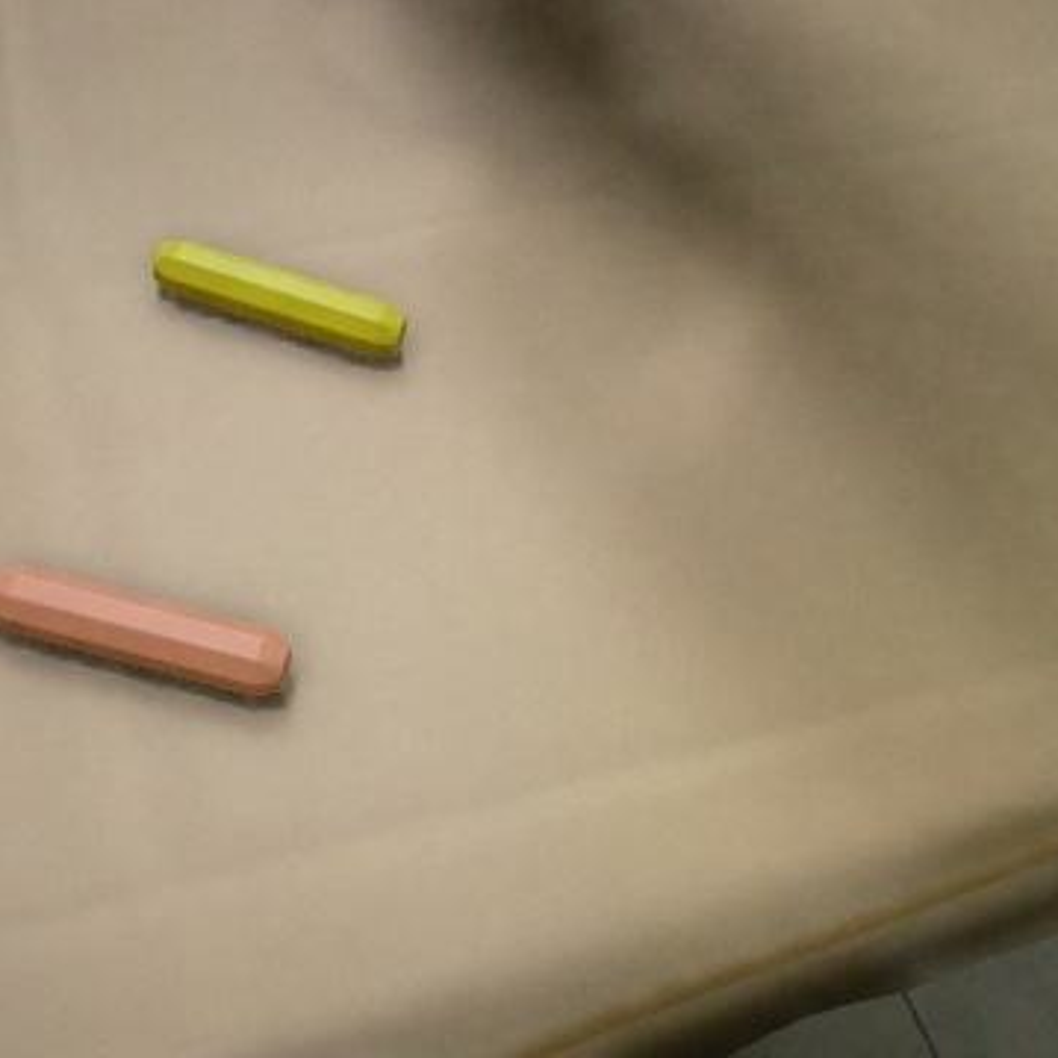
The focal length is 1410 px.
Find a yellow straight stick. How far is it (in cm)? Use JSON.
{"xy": [228, 287], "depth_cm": 45.6}
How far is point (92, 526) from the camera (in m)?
0.417
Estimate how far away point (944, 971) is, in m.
0.490
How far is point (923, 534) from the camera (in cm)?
42.9
